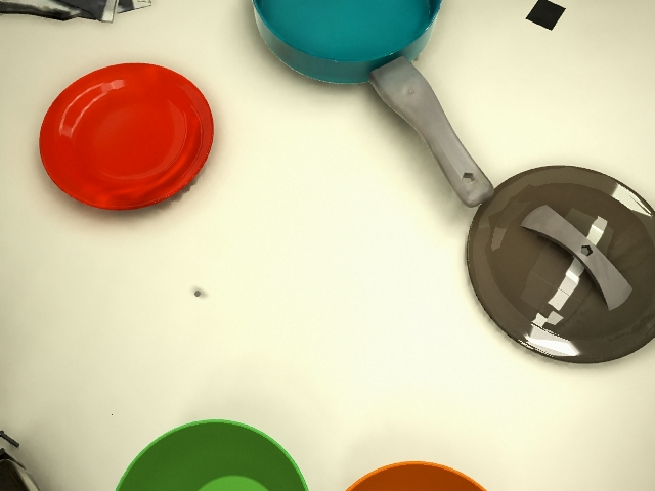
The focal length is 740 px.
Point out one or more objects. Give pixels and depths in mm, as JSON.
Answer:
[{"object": "teal round container", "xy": [375, 39], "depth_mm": 447}, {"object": "red plate", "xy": [104, 142], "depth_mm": 416}]

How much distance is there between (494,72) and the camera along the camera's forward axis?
1.453ft

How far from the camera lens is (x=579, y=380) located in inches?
14.79

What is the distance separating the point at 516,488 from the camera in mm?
356

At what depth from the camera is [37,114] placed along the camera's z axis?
1.404 feet

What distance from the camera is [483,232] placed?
399mm

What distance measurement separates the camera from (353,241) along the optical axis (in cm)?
40.1

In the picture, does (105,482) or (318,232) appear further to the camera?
(318,232)

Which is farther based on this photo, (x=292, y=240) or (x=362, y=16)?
(x=362, y=16)

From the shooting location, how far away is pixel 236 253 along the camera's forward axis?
398 millimetres

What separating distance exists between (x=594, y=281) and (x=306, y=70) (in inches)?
7.81

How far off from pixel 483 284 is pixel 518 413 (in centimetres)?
6.8

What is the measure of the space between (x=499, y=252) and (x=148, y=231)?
0.190 metres

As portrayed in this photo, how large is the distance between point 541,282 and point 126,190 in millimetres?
227

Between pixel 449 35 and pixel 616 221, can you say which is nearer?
pixel 616 221

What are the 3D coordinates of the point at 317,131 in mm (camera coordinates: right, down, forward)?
(-6, -66, 426)

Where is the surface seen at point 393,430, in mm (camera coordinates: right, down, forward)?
(33, 92, 365)

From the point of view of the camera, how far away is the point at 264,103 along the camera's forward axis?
433mm
